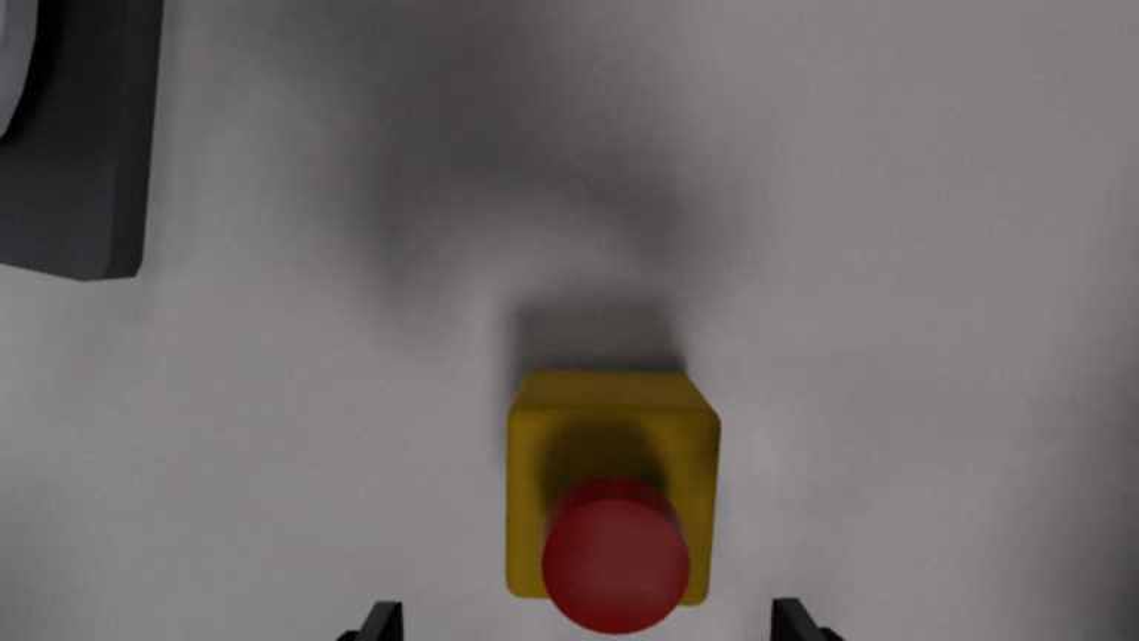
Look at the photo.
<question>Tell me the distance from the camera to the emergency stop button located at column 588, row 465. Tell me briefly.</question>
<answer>Around 0.162 m.</answer>
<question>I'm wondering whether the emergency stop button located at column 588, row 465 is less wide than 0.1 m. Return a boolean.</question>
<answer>True</answer>
